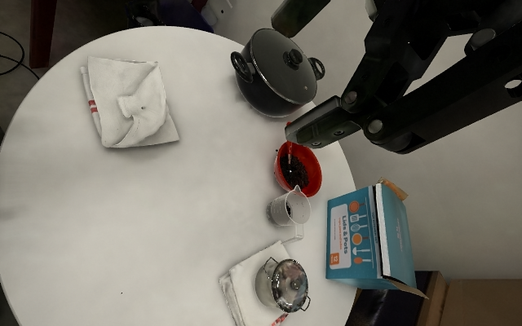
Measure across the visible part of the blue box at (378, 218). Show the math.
True size: about 28.9 cm
Edge pixels: (377, 289), (379, 179)
Size in pixels = sqrt((379 - 377)^2 + (289 - 179)^2) = 110 px
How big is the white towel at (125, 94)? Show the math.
True size: about 17.4 cm
Edge pixels: (116, 58), (140, 145)
Size in pixels = sqrt((140 - 116)^2 + (145 - 58)^2) = 90 px
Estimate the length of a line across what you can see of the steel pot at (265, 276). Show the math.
True size: about 9.9 cm
Edge pixels: (267, 306), (268, 259)
Size in pixels = sqrt((268 - 267)^2 + (306 - 259)^2) = 47 px
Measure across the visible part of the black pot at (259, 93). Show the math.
True size: about 23.1 cm
Edge pixels: (232, 52), (286, 115)
Size in pixels = sqrt((286 - 232)^2 + (115 - 52)^2) = 83 px
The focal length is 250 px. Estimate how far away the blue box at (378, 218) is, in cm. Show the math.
Depth = focal length * true size / size in pixels = 250 * 28.9 / 110 = 65.7 cm
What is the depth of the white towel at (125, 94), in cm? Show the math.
Depth = focal length * true size / size in pixels = 250 * 17.4 / 90 = 48.3 cm
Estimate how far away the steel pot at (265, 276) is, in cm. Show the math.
Depth = focal length * true size / size in pixels = 250 * 9.9 / 47 = 52.7 cm
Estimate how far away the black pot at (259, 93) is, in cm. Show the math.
Depth = focal length * true size / size in pixels = 250 * 23.1 / 83 = 69.6 cm
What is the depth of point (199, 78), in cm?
64.1
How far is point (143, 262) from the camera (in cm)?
43.0
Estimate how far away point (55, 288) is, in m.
0.355
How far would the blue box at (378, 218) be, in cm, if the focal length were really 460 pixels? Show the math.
Depth = focal length * true size / size in pixels = 460 * 28.9 / 110 = 120.9 cm
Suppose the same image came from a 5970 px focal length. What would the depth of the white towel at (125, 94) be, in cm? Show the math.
Depth = focal length * true size / size in pixels = 5970 * 17.4 / 90 = 1154.2 cm
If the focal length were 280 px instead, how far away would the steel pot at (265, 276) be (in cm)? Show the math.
Depth = focal length * true size / size in pixels = 280 * 9.9 / 47 = 59.0 cm
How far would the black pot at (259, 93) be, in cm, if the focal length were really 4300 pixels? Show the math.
Depth = focal length * true size / size in pixels = 4300 * 23.1 / 83 = 1196.7 cm
